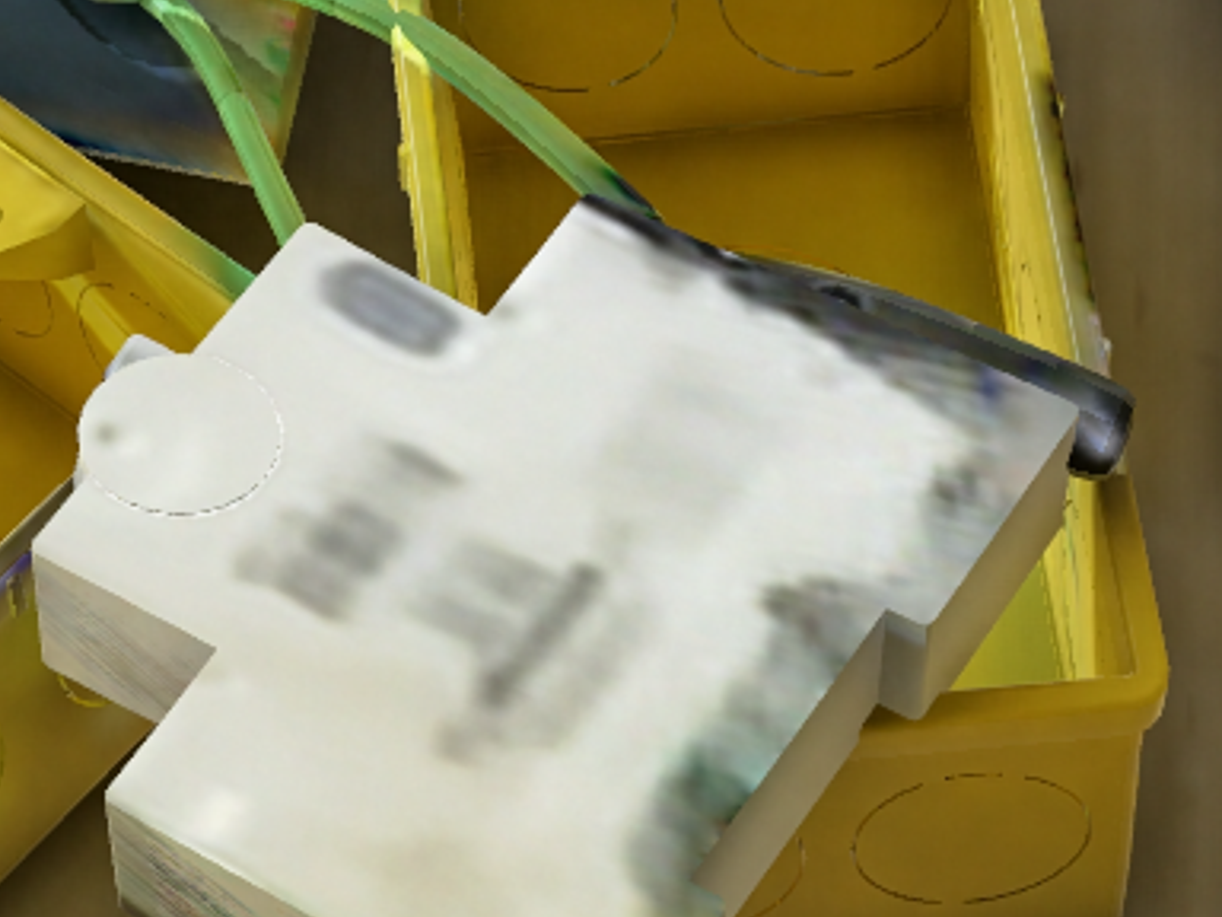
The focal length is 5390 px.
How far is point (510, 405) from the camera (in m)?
0.462
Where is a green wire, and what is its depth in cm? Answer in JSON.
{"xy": [281, 211], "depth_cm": 50.2}
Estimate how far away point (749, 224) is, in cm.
54.5
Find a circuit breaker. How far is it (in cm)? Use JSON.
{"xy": [501, 717], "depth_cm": 44.3}
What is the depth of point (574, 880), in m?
0.435
